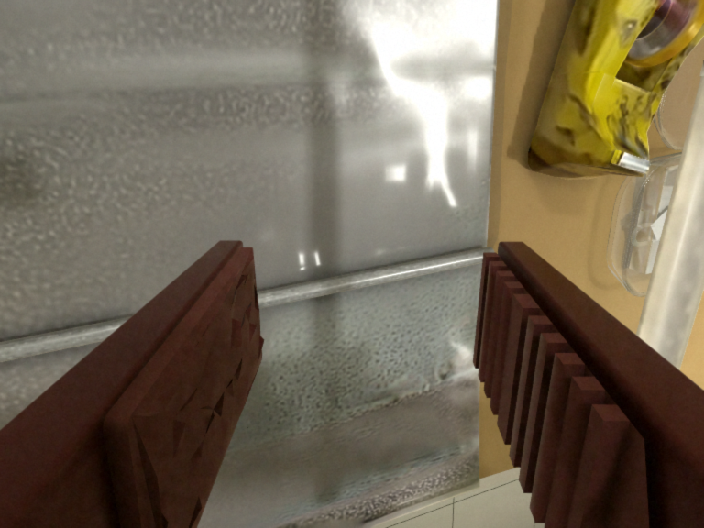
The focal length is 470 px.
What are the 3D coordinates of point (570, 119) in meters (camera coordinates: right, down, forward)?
(0.126, -0.083, 0.271)

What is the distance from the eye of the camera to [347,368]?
0.305 meters

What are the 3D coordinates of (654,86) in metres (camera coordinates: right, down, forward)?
(0.174, -0.102, 0.269)

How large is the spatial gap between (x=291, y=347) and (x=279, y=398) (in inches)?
1.40

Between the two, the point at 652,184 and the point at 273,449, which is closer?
the point at 273,449

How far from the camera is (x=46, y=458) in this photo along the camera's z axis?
3.1cm

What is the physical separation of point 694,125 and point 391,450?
0.280 meters

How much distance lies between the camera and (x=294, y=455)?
312 mm

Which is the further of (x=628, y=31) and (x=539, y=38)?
(x=539, y=38)

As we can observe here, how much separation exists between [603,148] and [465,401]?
7.88 inches

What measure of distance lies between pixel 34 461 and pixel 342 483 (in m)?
0.337

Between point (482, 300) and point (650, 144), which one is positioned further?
point (650, 144)

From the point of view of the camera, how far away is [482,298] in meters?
0.074

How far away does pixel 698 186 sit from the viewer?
13.9cm

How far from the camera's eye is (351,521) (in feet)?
1.153

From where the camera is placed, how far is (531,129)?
0.975 ft

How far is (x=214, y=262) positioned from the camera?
0.219ft
